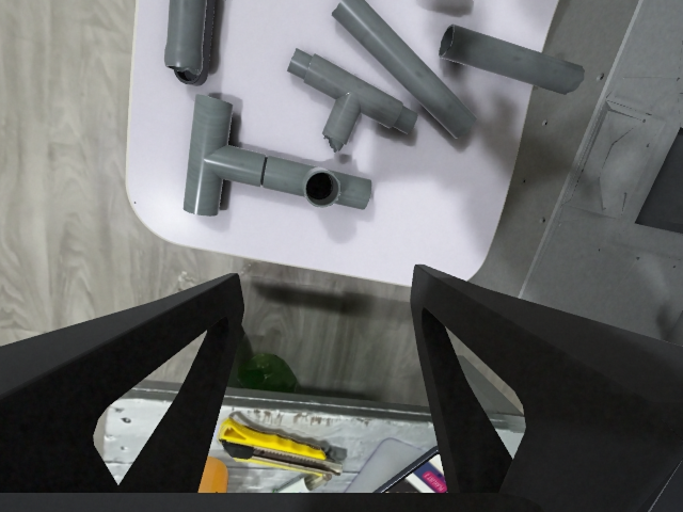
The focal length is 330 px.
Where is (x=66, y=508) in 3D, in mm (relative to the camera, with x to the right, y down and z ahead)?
(-20, 18, 24)

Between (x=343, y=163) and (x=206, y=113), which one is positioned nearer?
(x=206, y=113)

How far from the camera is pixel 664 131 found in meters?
0.405

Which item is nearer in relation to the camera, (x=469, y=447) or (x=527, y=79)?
(x=469, y=447)

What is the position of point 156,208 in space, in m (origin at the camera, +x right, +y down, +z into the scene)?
(-0.184, -0.047, 0.329)

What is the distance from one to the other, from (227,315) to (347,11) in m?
0.295

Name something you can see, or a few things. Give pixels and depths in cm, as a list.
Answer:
- long grey pipe (449, 113): 31.9 cm
- small grey tee (352, 102): 30.2 cm
- yellow utility knife (298, 452): 37.8 cm
- grey pipe fitting (338, 191): 28.2 cm

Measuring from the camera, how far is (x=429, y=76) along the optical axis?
0.305 meters

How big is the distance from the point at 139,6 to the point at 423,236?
339mm

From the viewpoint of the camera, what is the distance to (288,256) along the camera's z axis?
1.194ft

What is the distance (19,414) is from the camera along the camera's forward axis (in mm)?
36

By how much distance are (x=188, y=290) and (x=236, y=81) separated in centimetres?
29.0

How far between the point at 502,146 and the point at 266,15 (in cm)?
26.8

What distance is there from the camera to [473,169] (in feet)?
1.197

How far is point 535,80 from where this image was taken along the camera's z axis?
0.326m

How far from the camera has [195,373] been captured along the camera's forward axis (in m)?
0.085

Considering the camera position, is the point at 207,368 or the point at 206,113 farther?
the point at 206,113

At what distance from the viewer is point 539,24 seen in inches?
12.99
